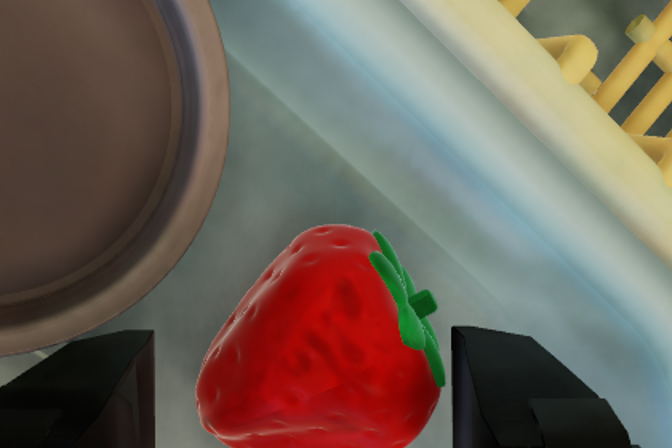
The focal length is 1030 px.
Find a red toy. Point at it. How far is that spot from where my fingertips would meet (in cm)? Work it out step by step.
Where the fingertips would meet: at (307, 391), depth ≈ 17.7 cm
Red toy: at (336, 391), depth ≈ 16.4 cm
Forward = object depth - fingertip depth = 16.4 - 17.7 = -1.3 cm
Right of the fingertips ≈ 0.5 cm
Down from the fingertips ≈ -0.1 cm
Total distance = √(forward² + right² + down²) = √((-1.3)² + 0.5² + (-0.1)²) = 1.4 cm
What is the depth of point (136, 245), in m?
0.145
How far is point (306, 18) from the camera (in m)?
0.143
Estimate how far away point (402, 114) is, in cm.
15.1
